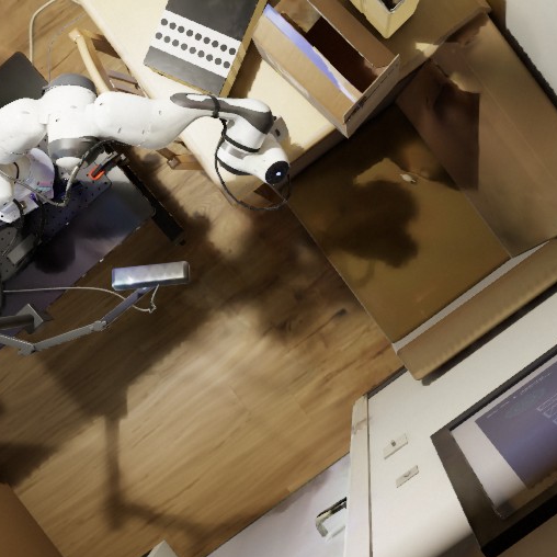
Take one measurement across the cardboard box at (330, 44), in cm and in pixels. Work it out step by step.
True size ≈ 25.4 cm
Edges: (293, 87), (355, 17)
Apparent size = sqrt((355 - 293)^2 + (87 - 17)^2) = 94 px
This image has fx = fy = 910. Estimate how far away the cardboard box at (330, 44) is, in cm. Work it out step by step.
Distance = focal length * true size / apparent size = 910 * 25.4 / 94 = 245.9 cm
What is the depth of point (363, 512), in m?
1.808
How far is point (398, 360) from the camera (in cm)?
336.1
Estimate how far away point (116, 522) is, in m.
3.443
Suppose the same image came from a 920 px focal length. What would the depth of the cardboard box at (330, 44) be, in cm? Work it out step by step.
Distance = focal length * true size / apparent size = 920 * 25.4 / 94 = 248.6 cm
